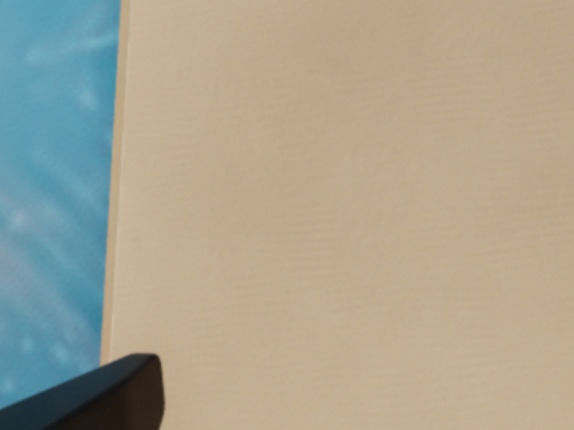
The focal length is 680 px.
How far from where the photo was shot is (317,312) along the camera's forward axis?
136 mm

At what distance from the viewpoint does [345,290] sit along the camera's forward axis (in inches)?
5.32

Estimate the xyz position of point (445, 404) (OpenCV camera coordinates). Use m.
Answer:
(0.030, 0.036, 0.126)

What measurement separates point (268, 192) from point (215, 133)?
1.8 centimetres

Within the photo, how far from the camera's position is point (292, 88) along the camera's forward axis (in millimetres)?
145

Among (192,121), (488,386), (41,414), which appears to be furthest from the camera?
(192,121)

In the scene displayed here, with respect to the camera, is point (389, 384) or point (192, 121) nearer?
point (389, 384)

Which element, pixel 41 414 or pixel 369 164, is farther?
pixel 369 164

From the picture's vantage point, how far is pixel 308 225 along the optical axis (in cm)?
13.9

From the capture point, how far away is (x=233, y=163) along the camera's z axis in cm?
14.6

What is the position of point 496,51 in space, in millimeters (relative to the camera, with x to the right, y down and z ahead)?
(42, -33, 134)

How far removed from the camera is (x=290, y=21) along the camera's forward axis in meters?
0.147

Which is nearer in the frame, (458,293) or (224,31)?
(458,293)

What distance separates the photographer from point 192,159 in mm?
149

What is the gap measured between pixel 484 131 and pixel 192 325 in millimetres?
71

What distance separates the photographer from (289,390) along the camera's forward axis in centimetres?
13.5

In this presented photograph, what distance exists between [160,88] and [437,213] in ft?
0.217

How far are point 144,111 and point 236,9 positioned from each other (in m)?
0.030

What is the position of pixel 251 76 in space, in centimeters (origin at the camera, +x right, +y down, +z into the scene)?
(-0.7, -2.9, 14.8)

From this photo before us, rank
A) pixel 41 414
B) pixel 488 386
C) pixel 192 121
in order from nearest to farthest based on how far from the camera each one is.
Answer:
pixel 41 414
pixel 488 386
pixel 192 121

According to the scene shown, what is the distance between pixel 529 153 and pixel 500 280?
2.5cm

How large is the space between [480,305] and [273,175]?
5.0 centimetres

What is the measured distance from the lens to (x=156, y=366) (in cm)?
10.6
